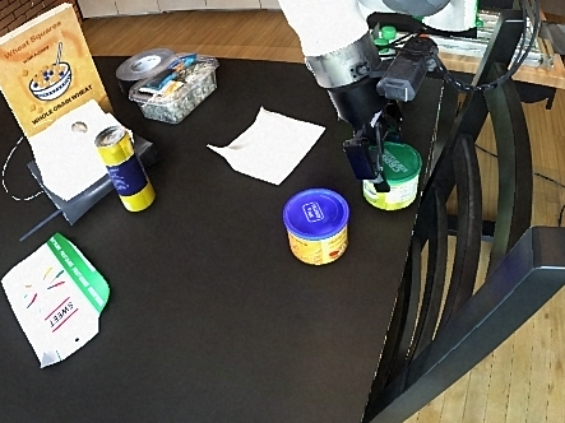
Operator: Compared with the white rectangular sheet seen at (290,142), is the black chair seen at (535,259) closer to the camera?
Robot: Yep
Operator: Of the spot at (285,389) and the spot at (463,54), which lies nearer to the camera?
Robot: spot at (285,389)
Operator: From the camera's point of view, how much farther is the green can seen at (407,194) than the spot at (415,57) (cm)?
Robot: 12.6
